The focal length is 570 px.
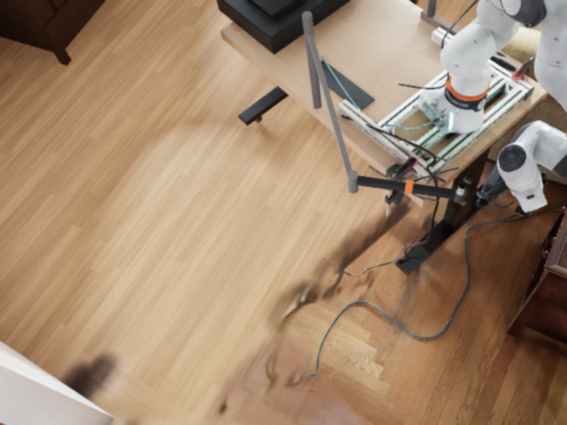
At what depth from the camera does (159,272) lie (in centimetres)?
257.7

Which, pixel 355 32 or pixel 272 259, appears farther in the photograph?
pixel 272 259

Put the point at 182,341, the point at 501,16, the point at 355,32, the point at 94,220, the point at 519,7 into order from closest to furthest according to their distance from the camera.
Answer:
1. the point at 519,7
2. the point at 501,16
3. the point at 355,32
4. the point at 182,341
5. the point at 94,220

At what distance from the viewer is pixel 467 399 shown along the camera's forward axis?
2148 mm

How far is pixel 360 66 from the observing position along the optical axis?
6.816ft

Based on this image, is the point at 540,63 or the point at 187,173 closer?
the point at 540,63

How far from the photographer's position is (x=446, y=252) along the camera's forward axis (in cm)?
245.2

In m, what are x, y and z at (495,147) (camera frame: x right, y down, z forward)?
(0.935, -0.287, 2.494)

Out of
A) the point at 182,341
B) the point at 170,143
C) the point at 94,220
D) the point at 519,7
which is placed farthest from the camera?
the point at 170,143

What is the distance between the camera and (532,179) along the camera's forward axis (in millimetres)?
1466

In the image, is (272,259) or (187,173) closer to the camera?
(272,259)

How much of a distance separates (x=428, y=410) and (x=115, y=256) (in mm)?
1526

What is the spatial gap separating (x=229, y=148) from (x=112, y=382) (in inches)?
48.68

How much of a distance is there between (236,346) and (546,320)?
3.924 feet

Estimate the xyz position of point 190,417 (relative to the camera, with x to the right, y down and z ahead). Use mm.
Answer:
(-366, 812, 2240)

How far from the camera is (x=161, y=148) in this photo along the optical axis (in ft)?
9.613

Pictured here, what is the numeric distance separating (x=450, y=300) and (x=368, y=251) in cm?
40.1

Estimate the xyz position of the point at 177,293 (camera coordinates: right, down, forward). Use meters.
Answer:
(-0.470, 0.360, 2.513)

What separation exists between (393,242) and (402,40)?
0.870 meters

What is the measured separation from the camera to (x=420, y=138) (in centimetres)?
185.1

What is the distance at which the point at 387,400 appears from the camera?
85.87 inches

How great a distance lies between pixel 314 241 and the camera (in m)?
2.558

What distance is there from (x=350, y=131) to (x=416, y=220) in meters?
0.774
